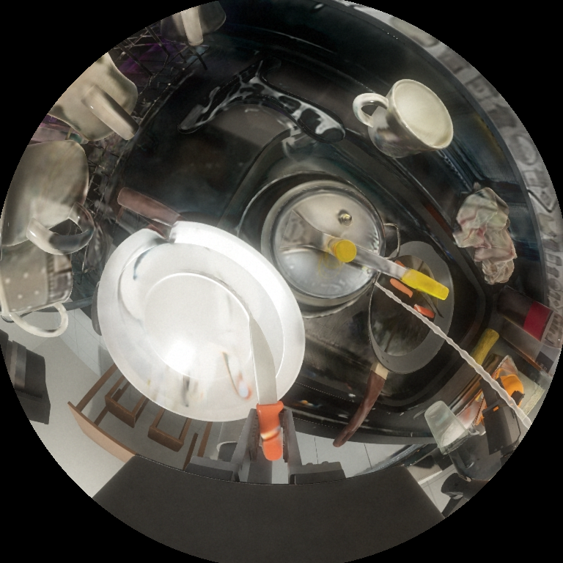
depth of pixel column 282, row 354
Round it. Say it as you would aloud.
nineteen centimetres
Find the distance between the drinking glass at column 439, row 416 and the camera. Round it. Say it as you would aloud.
twenty-eight centimetres
Seen from the camera, which is farther off, the dish cloth at column 490, row 214 or the mug at column 405, row 129?
the dish cloth
How far away from the viewer does pixel column 129, row 278 sit? Round it. Say it as you would aloud.
seventeen centimetres
Between the orange cutlery handle at column 267, row 414 and the drinking glass at column 439, row 416, how far is it? Round it. Say it as you would aloud.
forty-five centimetres
